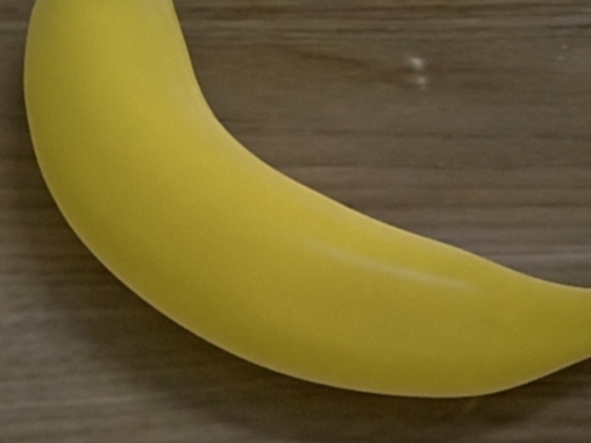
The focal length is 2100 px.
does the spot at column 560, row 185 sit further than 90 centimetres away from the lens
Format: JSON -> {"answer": false}
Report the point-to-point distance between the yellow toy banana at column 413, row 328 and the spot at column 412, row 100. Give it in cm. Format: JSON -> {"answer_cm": 10.6}
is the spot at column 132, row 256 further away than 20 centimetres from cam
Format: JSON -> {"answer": true}
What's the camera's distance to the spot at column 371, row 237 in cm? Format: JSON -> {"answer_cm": 39.0}
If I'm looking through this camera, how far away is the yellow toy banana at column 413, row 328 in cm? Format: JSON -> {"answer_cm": 38.3}
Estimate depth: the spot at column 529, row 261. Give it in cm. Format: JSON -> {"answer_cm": 43.6}
